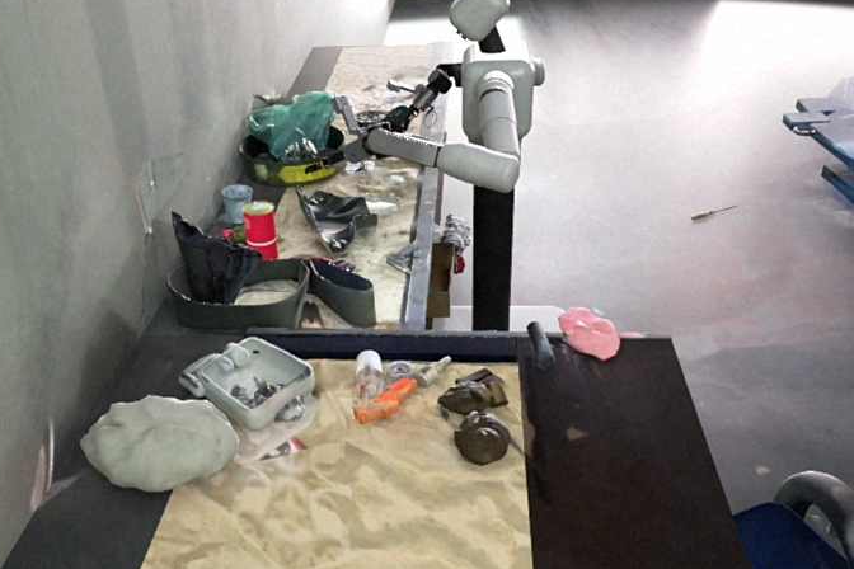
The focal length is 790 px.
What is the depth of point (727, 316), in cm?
323.8
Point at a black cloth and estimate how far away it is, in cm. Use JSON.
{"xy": [226, 261], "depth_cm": 204.5}
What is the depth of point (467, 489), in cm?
147.4
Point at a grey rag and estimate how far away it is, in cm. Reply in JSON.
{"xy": [145, 460], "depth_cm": 145.1}
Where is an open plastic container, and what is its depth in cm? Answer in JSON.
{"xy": [229, 375], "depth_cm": 181.1}
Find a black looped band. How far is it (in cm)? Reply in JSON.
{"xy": [356, 291], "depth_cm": 190.5}
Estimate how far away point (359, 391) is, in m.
1.68
